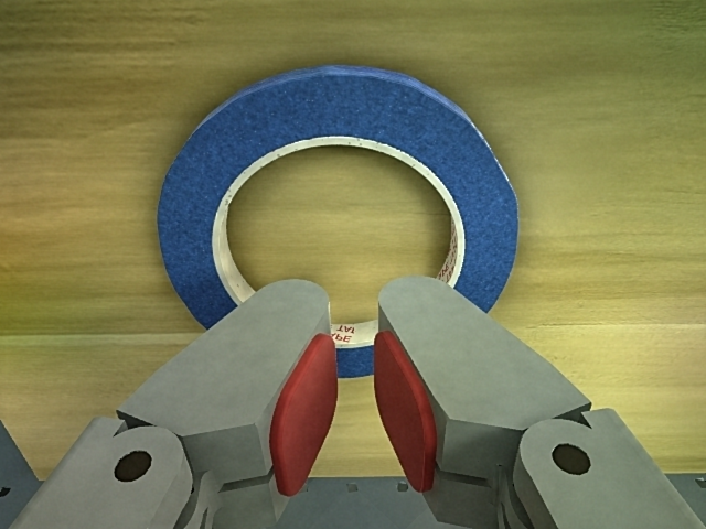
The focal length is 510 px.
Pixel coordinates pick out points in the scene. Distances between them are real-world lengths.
The Euclidean distance from the spot at 419,148 to the spot at 365,405 measures 0.13 m.
The depth of the blue tape roll at 215,161 is 0.15 m.
The distance from the camera to the spot at 365,405 is 0.23 m.
Along the optical axis, the spot at 93,397 lies beyond the spot at 280,335 by 0.11 m.
The distance between the lens and the spot at 393,387 is 0.11 m.
As for the spot at 519,432 and the spot at 419,148, the farther away is the spot at 419,148.
The segment joining the spot at 393,387 and the blue tape roll at 215,161 has a length of 0.08 m.
